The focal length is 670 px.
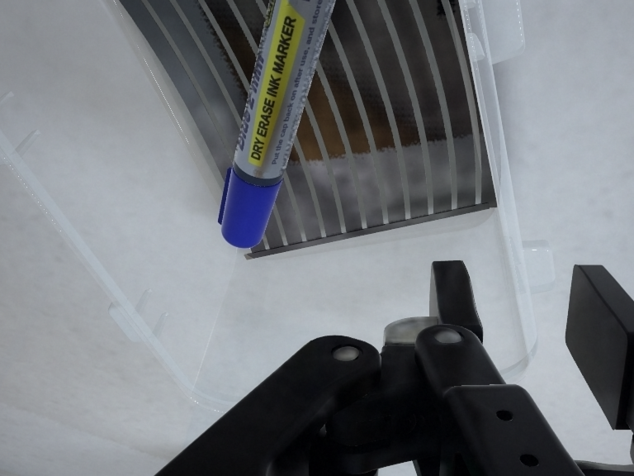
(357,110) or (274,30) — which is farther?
(357,110)

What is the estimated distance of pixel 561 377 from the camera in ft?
1.081

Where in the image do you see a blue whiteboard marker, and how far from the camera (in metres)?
[294,26], 0.194 metres

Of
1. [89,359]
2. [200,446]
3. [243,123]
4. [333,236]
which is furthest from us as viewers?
[89,359]

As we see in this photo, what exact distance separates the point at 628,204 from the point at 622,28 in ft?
0.242

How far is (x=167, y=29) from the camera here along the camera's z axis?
0.222 meters

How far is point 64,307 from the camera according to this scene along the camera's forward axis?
0.335m

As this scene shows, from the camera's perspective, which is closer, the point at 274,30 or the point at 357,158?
the point at 274,30

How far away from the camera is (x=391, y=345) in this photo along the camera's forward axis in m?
0.128

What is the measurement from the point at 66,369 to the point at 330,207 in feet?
0.643

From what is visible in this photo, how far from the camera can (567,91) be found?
0.224m

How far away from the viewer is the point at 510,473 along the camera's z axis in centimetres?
7.8

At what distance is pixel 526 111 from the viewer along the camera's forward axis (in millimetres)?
231

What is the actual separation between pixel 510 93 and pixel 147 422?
0.945 feet

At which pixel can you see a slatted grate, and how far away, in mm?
(393, 188), 254 mm

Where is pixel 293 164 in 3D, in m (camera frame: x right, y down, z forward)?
(-0.009, -0.028, 0.253)

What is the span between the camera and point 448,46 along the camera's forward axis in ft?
0.696

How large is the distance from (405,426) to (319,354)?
0.068ft

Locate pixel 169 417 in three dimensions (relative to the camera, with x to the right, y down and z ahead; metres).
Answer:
(-0.085, 0.104, 0.395)
